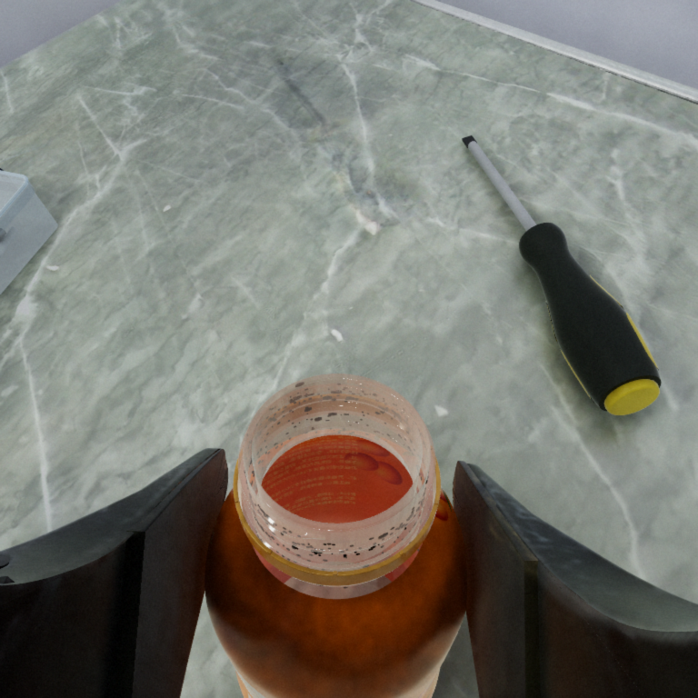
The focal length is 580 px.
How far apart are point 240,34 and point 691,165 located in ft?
1.152

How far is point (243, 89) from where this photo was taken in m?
0.426

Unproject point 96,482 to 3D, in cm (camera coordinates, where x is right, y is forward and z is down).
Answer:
(-11.8, 26.9, 6.2)

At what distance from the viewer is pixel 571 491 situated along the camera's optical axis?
23.6 cm

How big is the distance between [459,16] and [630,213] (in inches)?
10.34

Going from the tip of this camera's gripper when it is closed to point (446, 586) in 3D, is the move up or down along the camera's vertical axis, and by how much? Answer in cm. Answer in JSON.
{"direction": "down", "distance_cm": 2.4}

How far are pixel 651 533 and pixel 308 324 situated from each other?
0.179 meters

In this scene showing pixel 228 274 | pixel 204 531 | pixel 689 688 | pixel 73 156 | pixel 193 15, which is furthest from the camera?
pixel 193 15

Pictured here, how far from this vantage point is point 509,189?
318 mm

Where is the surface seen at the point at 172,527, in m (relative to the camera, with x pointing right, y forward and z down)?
(-0.033, 0.107, 0.033)

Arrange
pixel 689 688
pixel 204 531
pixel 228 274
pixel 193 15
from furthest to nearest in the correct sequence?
pixel 193 15, pixel 228 274, pixel 204 531, pixel 689 688

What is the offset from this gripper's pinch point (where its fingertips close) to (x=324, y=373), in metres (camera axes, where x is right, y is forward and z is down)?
(-0.010, 0.139, -0.014)

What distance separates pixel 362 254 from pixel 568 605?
10.32 inches

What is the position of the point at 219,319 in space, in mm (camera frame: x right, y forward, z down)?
(-70, 311, -16)

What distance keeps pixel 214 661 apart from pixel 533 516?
0.168 m

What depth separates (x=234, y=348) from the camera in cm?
29.9

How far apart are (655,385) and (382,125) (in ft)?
0.798

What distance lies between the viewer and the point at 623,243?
0.985 ft

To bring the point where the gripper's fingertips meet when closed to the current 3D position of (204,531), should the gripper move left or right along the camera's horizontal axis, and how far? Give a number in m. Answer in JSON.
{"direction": "left", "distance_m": 0.031}

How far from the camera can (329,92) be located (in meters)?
0.408

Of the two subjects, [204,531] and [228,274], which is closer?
[204,531]

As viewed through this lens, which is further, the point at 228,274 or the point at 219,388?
the point at 228,274

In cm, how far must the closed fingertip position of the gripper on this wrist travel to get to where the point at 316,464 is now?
2.6

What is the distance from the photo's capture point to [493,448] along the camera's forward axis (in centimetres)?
25.0

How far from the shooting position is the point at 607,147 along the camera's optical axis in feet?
1.114

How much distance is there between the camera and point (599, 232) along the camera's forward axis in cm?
30.6
